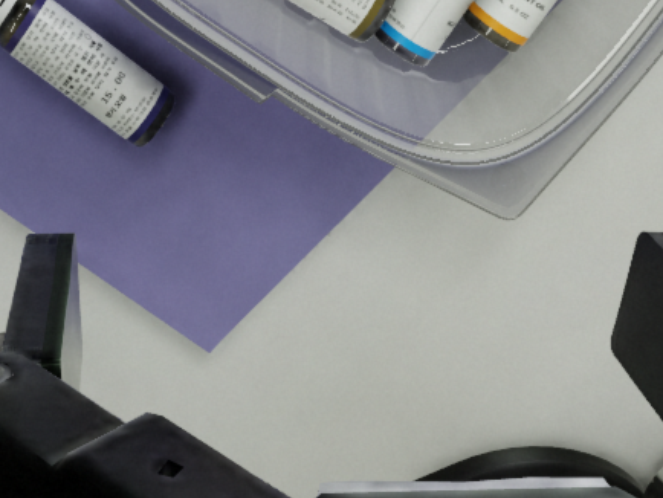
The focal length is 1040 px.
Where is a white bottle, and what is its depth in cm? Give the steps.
Location: (124, 97)
Edge pixels: (10, 11), (162, 125)
Span in pixels = √((162 − 10)² + (125 − 11)²) = 190 px
True span ≈ 6.3 cm
Depth = focal length × true span ÷ span in pixels = 1040 × 6.3 ÷ 190 = 34.5 cm
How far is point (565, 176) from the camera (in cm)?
40.3
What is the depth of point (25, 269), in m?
0.144
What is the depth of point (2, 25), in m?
0.353
